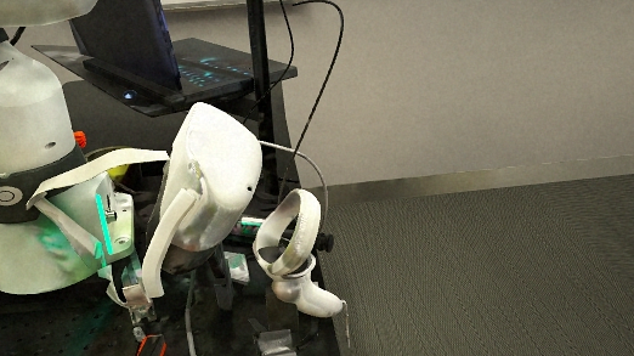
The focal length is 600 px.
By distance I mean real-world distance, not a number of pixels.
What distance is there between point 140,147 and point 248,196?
25.64 inches

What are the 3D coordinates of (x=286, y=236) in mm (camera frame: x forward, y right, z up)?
(800, -42, -78)

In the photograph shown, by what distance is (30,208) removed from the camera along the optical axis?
2.075 feet

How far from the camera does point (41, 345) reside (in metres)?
0.64

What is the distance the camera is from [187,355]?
25.00 inches

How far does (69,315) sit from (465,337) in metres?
1.47

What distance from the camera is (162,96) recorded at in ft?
2.78

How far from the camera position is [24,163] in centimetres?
61.7

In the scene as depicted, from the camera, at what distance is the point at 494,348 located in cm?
184.8

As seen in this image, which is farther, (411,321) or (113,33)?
(411,321)

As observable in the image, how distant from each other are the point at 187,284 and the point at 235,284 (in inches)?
2.41

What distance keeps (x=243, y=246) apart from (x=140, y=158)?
0.26m

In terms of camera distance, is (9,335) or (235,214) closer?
(235,214)

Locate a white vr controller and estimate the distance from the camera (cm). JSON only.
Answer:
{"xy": [289, 254], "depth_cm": 57.4}

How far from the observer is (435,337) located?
1.91 m

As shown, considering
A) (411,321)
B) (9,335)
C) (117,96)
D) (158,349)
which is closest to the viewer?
(158,349)

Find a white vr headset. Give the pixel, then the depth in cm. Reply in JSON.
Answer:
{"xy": [218, 198], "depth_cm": 55.5}

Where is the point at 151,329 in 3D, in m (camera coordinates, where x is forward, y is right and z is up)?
(0.676, -0.187, -0.171)

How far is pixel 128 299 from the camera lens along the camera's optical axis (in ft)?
1.93
